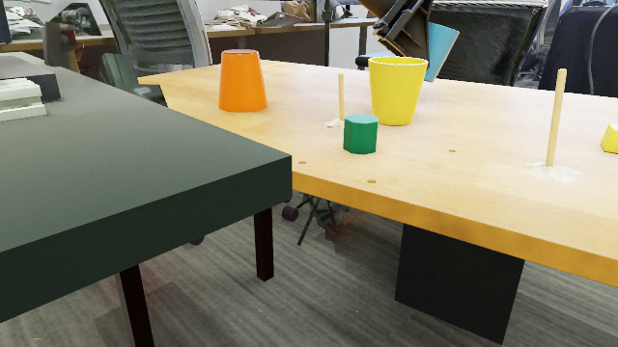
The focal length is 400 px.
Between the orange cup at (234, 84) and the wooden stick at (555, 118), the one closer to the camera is the wooden stick.
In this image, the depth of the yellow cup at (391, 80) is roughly 50.5 cm.
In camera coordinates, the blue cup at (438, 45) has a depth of 60.8 cm.
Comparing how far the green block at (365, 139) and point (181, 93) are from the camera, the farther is point (181, 93).
